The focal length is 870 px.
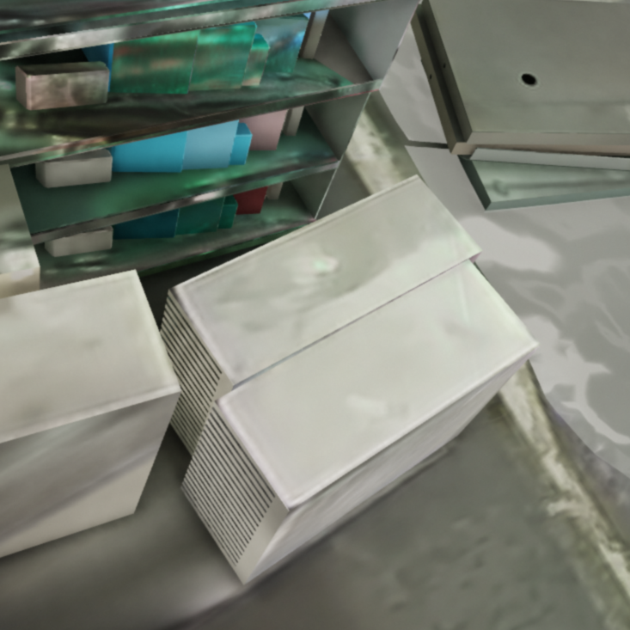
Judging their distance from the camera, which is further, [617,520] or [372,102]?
[372,102]

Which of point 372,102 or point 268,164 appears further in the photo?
point 372,102

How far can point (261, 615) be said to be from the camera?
1.496 ft

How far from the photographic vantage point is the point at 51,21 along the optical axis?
33.2 cm

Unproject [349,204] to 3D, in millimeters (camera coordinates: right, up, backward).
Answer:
(24, 79, -613)

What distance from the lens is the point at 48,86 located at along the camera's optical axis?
39.4 centimetres

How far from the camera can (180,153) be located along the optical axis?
1.554 ft

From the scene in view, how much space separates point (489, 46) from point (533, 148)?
89 millimetres

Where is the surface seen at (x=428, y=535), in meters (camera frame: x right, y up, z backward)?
(0.066, -0.128, -0.502)

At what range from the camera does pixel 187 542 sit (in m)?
0.465

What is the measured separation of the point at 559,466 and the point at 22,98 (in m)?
0.380

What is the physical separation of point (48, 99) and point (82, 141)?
0.082 feet

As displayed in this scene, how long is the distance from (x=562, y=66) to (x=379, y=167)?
17.2 cm

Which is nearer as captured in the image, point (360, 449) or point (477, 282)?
point (360, 449)

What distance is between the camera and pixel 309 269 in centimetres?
43.3

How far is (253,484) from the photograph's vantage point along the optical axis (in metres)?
0.387

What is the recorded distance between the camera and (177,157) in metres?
0.476
